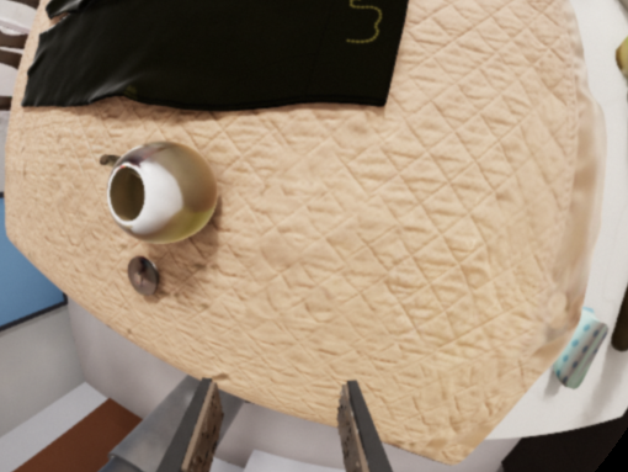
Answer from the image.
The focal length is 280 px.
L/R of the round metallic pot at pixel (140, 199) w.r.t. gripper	Left.
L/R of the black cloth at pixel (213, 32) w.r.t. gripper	Left.
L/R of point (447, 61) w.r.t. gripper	Right.
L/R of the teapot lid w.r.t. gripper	Left.
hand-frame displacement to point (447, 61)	13.9cm to the right; 19.6cm up; 11.7cm forward.
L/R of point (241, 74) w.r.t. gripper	Left.
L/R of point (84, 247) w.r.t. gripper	Left.
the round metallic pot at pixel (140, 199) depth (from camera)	23.4cm.
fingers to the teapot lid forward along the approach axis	15.9cm.
